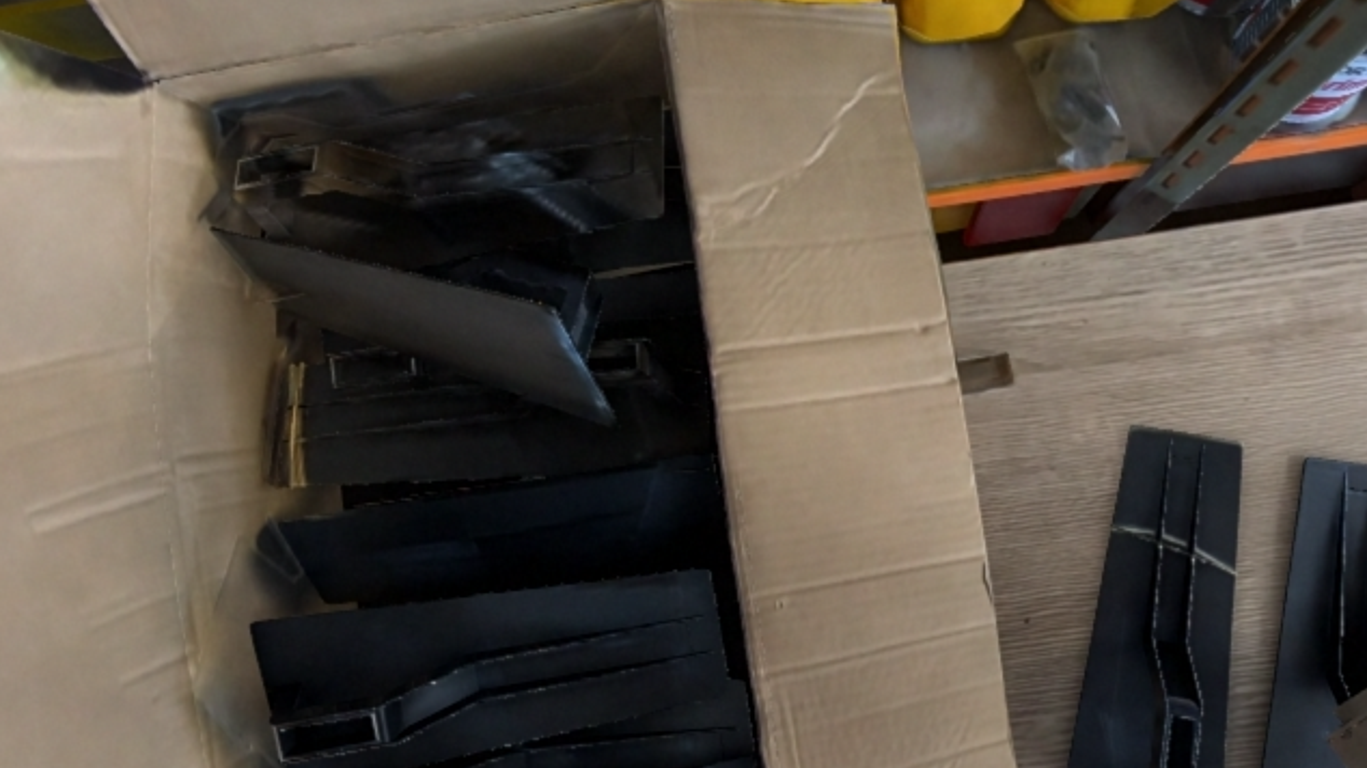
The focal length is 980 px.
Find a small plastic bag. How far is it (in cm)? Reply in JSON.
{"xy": [1102, 139], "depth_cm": 77.4}
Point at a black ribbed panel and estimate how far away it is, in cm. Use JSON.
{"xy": [1122, 725], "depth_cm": 75.1}
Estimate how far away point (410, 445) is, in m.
0.675
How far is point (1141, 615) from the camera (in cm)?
76.1
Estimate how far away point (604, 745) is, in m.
0.672
